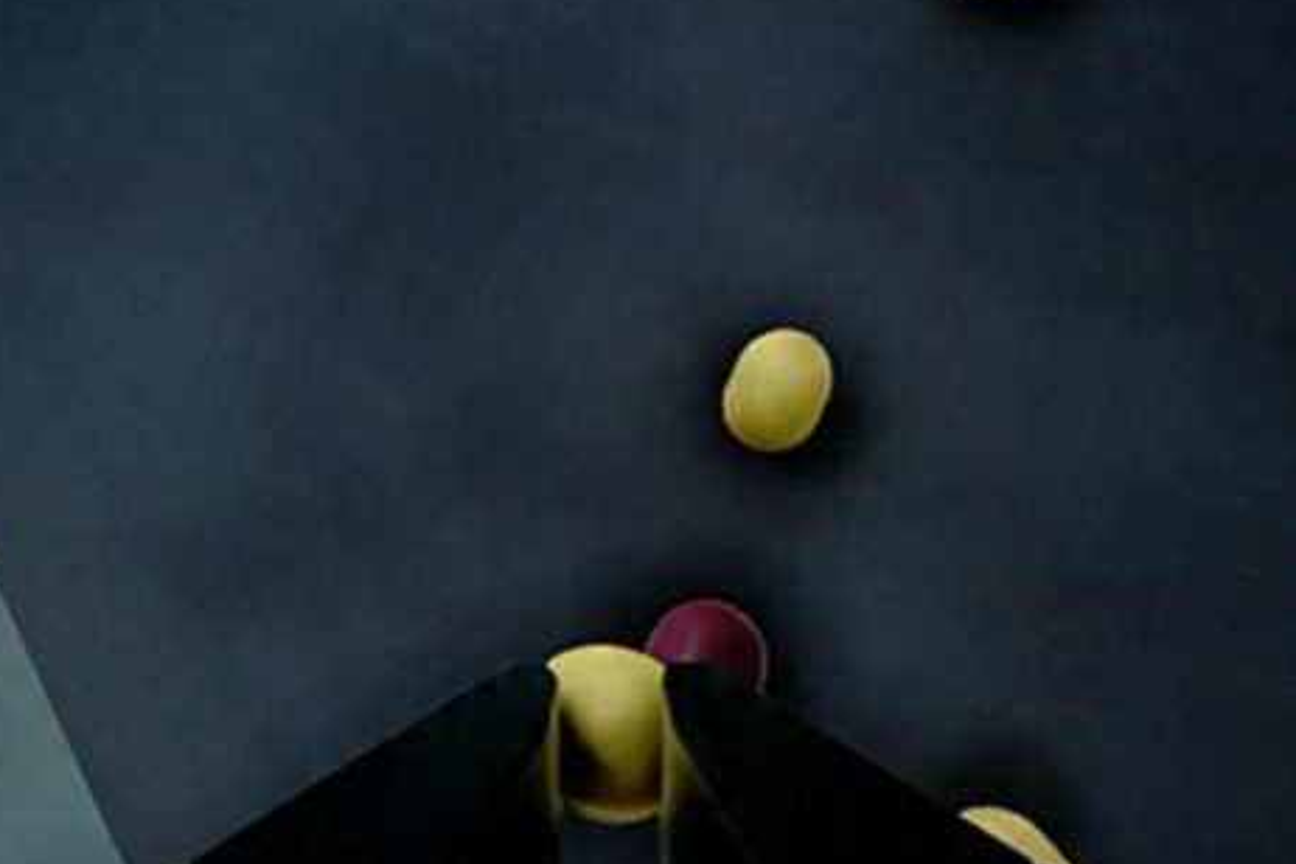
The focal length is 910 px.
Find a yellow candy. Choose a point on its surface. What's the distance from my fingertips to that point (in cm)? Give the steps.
Where the fingertips would meet: pixel (608, 736), depth ≈ 6.9 cm
Yellow candy: pixel (610, 719), depth ≈ 6.0 cm
Forward = object depth − fingertip depth = 6.0 − 6.9 = -0.9 cm
Right of the fingertips ≈ 0.0 cm
Down from the fingertips ≈ -0.5 cm
Straight-line distance = √(forward² + right² + down²) = √((-0.9)² + 0.0² + (-0.5)²) = 1.0 cm
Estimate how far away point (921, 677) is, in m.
0.101
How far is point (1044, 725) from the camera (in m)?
0.098
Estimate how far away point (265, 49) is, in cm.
13.9
